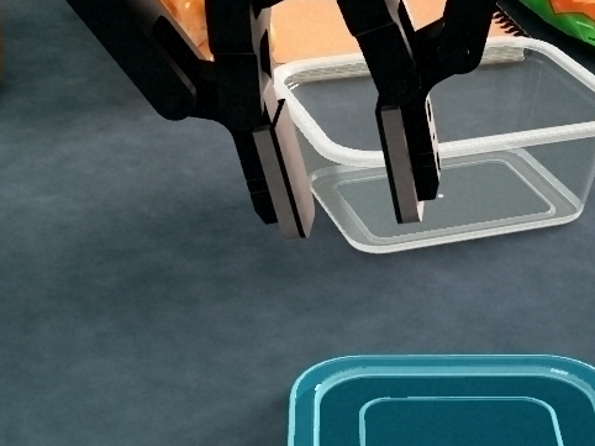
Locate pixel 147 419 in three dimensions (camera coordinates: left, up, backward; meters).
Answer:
(0.054, -0.070, -0.505)

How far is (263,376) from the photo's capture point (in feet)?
1.732

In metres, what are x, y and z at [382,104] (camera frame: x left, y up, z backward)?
(-0.024, 0.033, -0.393)

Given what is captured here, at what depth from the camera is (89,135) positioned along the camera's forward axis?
0.728m

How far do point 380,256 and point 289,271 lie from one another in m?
0.041

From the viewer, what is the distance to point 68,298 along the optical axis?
58.1 cm

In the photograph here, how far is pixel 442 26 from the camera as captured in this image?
1.265 ft

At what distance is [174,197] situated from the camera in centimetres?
66.3

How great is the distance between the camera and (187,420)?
503 millimetres

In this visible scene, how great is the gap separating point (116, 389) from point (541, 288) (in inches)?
7.17

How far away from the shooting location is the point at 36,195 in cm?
66.6

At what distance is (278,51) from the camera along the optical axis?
79.5cm

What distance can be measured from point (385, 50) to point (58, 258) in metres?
0.271

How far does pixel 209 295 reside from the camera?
581 millimetres

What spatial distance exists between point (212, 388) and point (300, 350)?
0.135ft

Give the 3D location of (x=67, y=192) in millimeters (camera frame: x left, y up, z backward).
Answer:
(109, 15, -669)
